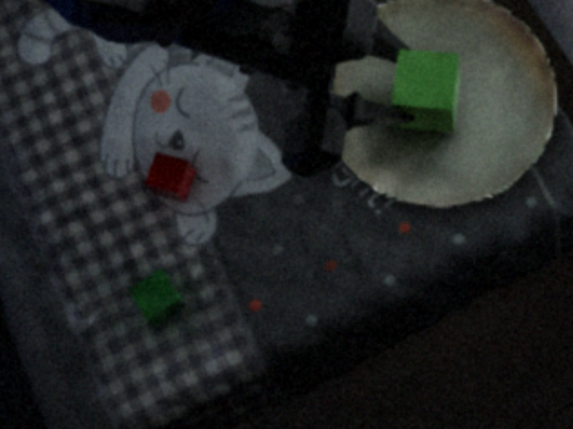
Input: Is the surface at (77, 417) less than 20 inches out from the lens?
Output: no
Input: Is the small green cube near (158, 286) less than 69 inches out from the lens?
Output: yes
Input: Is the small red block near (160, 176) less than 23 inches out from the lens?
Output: no
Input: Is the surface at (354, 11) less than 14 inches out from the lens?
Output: no
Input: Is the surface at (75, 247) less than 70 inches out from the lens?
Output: yes
